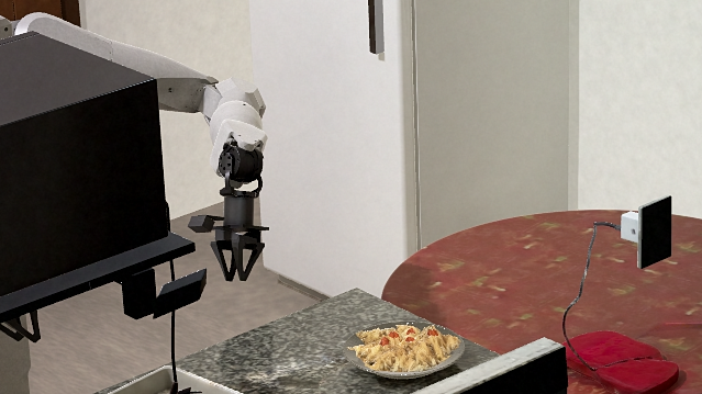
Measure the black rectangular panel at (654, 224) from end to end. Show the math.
Physical size ≈ 11.9 cm
Edge pixels: (654, 263), (655, 199)
Size in the image = √((655 − 654)² + (263 − 199)²) = 64 px
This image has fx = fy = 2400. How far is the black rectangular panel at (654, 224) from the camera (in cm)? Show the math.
Distance from the camera = focal length × physical size ÷ size in the image = 2400 × 11.9 ÷ 64 = 446.2 cm
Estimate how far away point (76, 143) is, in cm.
333.3
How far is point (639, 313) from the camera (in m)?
5.010
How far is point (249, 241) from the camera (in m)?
4.460
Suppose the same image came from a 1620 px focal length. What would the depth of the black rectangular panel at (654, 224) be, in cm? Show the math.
Distance from the camera = focal length × physical size ÷ size in the image = 1620 × 11.9 ÷ 64 = 301.2 cm
